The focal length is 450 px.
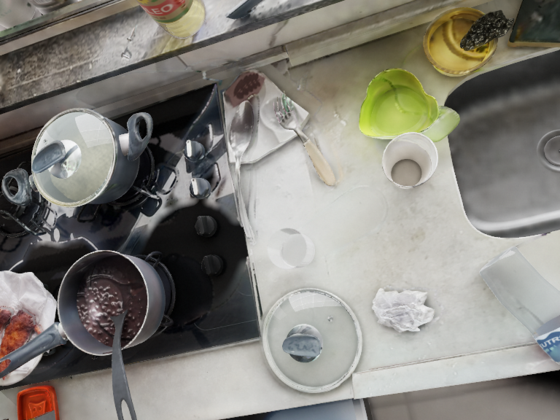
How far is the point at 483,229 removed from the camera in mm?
869

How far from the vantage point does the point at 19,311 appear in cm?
81.1

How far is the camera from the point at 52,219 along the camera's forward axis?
3.009 ft

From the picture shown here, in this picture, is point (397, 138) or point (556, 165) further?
point (556, 165)

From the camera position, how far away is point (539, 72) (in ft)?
2.710

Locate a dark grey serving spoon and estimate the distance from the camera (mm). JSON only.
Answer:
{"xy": [119, 392], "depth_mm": 652}

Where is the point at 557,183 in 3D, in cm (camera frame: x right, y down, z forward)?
(52.8, -5.1, 85.6)

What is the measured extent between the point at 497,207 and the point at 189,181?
0.598 metres

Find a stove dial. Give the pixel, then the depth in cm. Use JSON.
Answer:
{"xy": [197, 149], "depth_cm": 84.1}

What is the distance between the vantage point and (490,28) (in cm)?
71.3

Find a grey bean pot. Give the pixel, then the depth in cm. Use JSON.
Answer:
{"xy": [138, 280], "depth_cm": 75.1}

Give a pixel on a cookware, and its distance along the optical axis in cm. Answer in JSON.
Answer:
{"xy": [67, 145], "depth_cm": 73.3}

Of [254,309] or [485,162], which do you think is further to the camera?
[485,162]

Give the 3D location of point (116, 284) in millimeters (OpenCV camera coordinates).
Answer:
(-276, 126, 760)

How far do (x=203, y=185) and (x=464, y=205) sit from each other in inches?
20.01

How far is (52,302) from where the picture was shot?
0.803 metres

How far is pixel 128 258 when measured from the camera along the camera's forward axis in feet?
2.346

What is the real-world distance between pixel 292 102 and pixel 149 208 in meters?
0.340

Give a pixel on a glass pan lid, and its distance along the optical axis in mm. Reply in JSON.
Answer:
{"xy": [323, 336], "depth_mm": 740}

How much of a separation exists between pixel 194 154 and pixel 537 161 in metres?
0.658

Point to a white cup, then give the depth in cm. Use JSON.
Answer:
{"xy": [416, 166], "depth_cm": 76.2}

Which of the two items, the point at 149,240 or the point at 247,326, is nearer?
the point at 247,326

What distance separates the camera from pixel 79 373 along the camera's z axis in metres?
0.858
